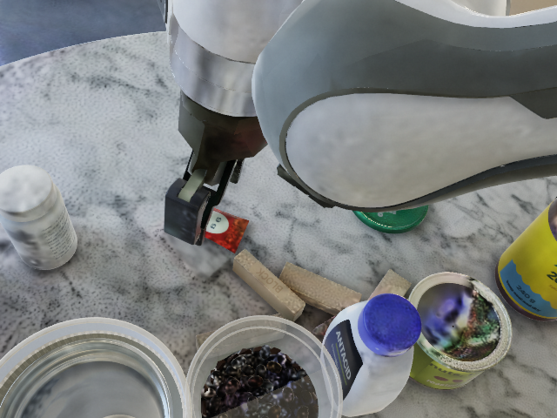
From the look of it, the wooden block at (251,273) is 491 mm from the camera.
Of the surface at (357,112) and the white pill bottle at (51,248), the one with the larger depth is the white pill bottle at (51,248).
In this image, the depth of the red sachet at (229,226) is roughly 536 mm.
The surface at (426,353) is at a depth of 437 mm.
The camera is separated from the surface at (520,116) by 191 mm.
The real-world distance between the surface at (283,360) and the red sachet at (229,226) is approximately 183 mm.
